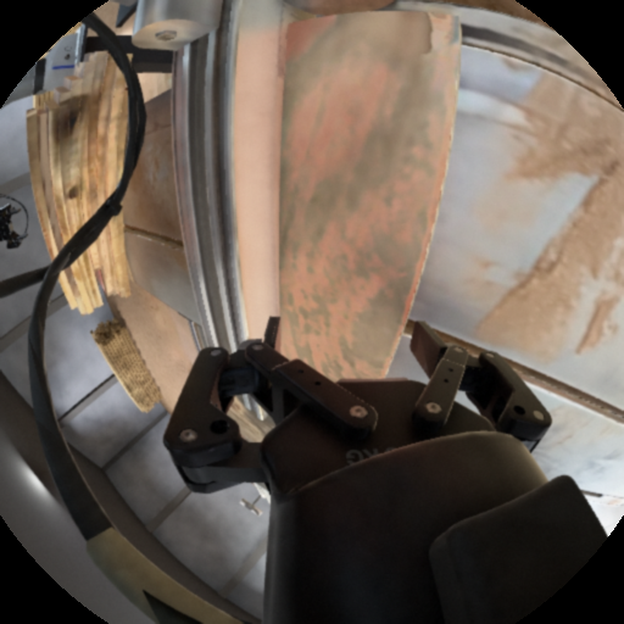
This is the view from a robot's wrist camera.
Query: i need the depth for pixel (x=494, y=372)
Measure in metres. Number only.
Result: 0.10
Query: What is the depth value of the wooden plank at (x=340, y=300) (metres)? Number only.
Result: 0.18
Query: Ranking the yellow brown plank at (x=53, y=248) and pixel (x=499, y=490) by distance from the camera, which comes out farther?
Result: yellow brown plank at (x=53, y=248)
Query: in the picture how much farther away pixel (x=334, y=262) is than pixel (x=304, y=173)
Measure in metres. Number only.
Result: 0.02
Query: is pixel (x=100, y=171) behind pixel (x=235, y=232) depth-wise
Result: Yes.
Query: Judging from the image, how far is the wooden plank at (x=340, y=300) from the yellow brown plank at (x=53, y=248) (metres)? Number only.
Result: 0.47
